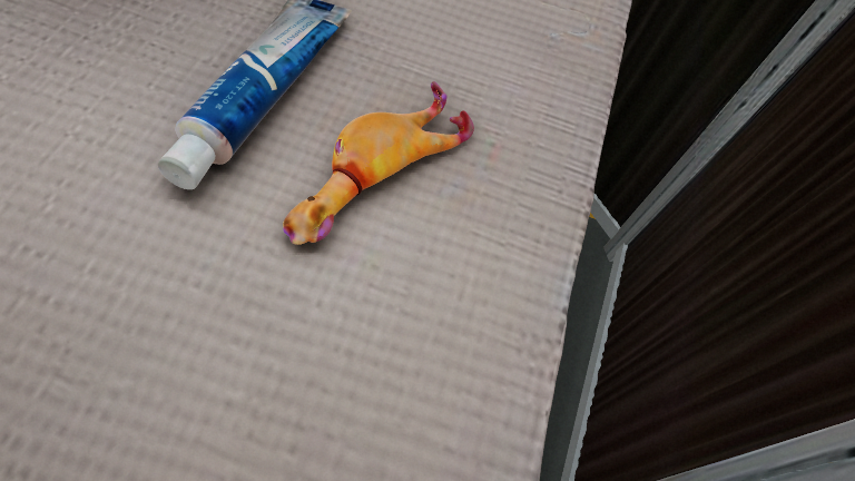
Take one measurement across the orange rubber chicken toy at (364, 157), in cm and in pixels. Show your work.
True size ~ 4.0 cm
Edge pixels: (344, 127), (380, 180)
Size in pixels = sqrt((380 - 344)**2 + (180 - 127)**2) = 64 px
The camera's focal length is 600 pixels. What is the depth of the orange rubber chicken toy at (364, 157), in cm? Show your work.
Distance from the camera = focal length * true size / size in pixels = 600 * 4.0 / 64 = 37.5 cm
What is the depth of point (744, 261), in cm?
70.2
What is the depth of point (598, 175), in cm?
119.5
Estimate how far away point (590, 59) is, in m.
0.501
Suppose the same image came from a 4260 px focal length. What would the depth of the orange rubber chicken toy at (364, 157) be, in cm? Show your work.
Distance from the camera = focal length * true size / size in pixels = 4260 * 4.0 / 64 = 266.2 cm
